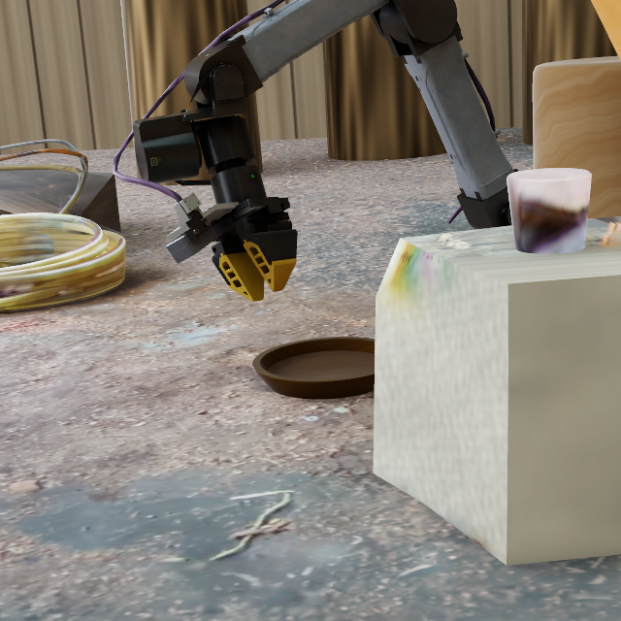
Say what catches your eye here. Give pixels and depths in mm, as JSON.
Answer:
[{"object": "wooden dish", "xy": [316, 378], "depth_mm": 1133}, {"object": "yellow coiled hose", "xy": [31, 252], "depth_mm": 1875}, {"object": "small pale pink cylinder", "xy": [557, 201], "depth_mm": 756}]

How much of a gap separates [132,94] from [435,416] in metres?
2.242

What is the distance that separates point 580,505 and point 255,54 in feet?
2.156

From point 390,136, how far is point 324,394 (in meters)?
2.066

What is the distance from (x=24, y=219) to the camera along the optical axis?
1857mm

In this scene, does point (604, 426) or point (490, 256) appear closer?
point (604, 426)

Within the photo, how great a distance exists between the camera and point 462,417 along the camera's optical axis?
0.770 metres

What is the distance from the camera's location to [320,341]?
1.224 m

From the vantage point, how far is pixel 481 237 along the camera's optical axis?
0.847m

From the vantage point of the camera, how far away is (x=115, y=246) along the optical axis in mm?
1687

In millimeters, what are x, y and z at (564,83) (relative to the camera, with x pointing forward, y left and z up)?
(1734, -405, 361)

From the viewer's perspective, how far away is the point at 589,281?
693 millimetres

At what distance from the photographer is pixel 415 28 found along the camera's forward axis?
1.227 metres

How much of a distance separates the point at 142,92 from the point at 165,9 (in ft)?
0.739

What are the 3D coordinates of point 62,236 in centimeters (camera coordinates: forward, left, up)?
(186.0, 42.4, 12.7)

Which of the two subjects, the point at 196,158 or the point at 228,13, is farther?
the point at 228,13

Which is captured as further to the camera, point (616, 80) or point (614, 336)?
point (616, 80)

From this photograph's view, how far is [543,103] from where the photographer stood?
70.37 inches
